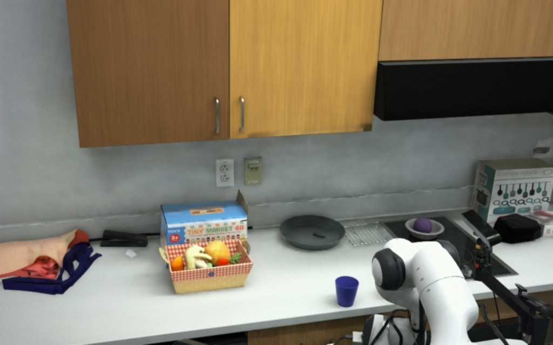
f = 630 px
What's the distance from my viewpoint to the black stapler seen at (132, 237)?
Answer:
Around 2.31m.
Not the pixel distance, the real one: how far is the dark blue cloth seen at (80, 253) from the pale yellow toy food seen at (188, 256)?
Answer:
Around 0.47m.
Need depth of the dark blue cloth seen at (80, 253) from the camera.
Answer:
Around 2.25m.
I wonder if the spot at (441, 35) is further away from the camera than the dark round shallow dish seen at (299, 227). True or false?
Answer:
False.
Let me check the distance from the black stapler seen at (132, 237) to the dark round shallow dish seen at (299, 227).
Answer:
Around 0.65m.
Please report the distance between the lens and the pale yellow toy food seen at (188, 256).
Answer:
Around 2.02m.
